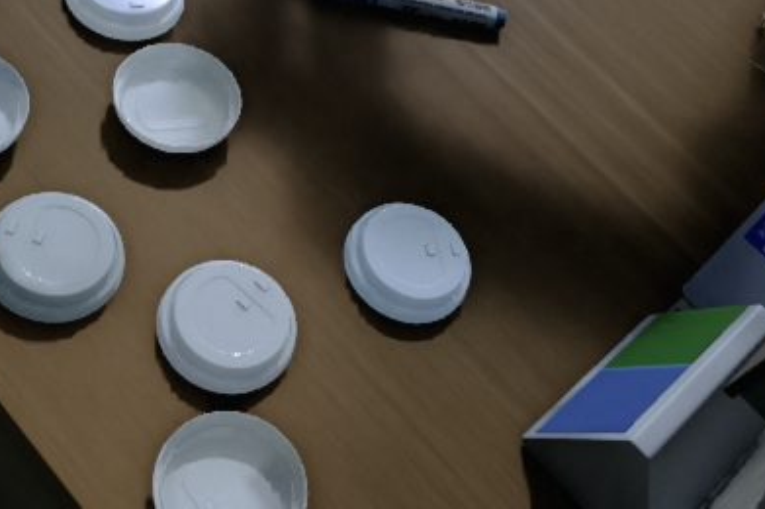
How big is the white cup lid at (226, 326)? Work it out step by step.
Real span ≈ 8.0 cm
Edge pixels: (157, 326), (294, 326)
Apparent span = 294 − 157 = 137 px
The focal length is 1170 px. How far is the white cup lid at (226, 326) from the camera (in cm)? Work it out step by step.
Depth = focal length × real span / apparent span = 1170 × 8.0 / 137 = 68.3 cm
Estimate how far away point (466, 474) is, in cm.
66.2
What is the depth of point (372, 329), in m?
0.70
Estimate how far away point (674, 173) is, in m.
0.83
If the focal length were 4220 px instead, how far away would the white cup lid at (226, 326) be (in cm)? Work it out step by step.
Depth = focal length × real span / apparent span = 4220 × 8.0 / 137 = 246.4 cm
